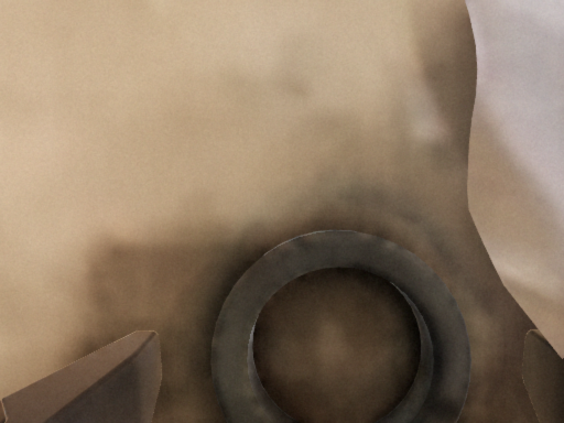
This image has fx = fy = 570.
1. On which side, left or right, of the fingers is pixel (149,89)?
left
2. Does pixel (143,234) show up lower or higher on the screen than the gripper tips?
higher
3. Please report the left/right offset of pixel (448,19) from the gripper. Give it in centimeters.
2.4cm right
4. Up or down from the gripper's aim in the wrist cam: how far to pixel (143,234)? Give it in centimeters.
1.9cm up
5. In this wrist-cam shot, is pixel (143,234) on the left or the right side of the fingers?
left
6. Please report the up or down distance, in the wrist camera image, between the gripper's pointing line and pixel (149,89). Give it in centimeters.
4.9cm up
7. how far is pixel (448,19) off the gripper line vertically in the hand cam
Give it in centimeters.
6.3cm up
